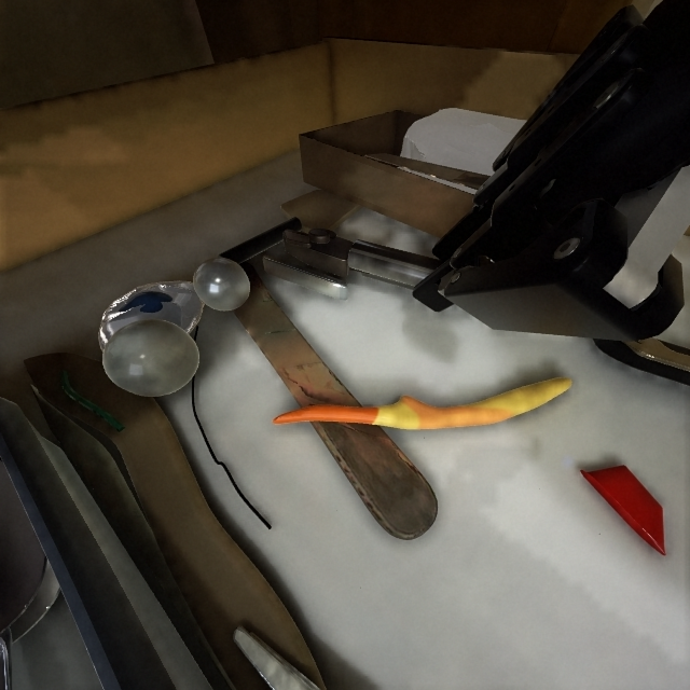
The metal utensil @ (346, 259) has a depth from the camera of 7.2 inches.
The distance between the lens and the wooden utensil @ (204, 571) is 3.9 inches.
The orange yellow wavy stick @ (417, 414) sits 5.3 inches from the camera.
